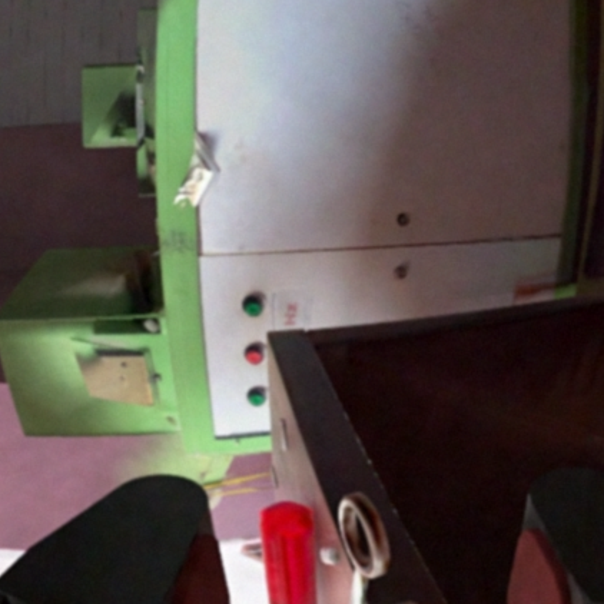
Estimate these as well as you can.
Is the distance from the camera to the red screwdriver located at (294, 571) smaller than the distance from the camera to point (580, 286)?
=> Yes.
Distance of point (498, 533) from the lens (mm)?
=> Around 425 millimetres.
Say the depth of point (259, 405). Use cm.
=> Around 74.4 centimetres.
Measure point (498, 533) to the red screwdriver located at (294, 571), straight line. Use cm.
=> Around 31.0 centimetres.
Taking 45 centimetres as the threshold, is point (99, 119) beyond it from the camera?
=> Yes.
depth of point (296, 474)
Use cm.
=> Around 24.6 centimetres.
